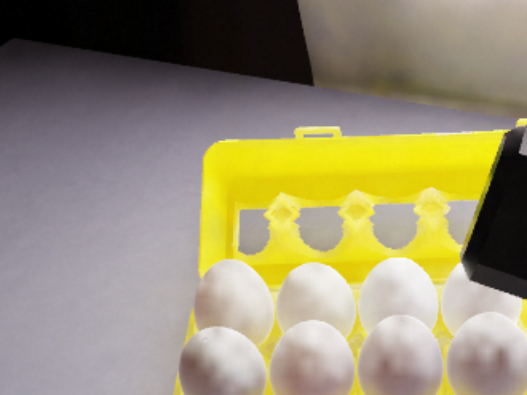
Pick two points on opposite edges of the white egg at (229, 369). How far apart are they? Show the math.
Actual size ≈ 4.1 cm
Edges: (179, 377), (264, 365)
Size in pixels = √((264 − 179)² + (377 − 365)²) = 86 px
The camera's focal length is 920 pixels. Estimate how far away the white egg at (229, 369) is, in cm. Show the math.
Distance = focal length × actual size ÷ size in pixels = 920 × 4.1 ÷ 86 = 43.9 cm
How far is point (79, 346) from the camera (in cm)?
52.0
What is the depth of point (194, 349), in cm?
42.6
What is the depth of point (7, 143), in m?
0.698
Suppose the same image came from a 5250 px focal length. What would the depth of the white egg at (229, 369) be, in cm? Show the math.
Distance = focal length × actual size ÷ size in pixels = 5250 × 4.1 ÷ 86 = 250.3 cm
